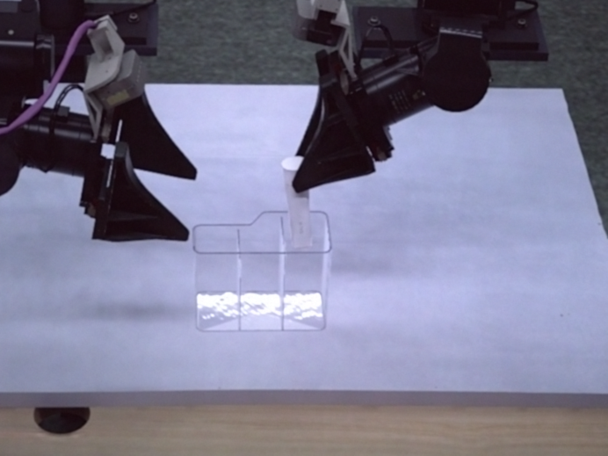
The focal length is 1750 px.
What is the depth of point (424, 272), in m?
1.760
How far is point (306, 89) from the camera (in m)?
2.007
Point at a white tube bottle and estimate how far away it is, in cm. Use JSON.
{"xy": [300, 204], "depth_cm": 162.9}
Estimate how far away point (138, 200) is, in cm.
155.2
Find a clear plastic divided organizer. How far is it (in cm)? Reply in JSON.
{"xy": [243, 294], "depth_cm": 165.0}
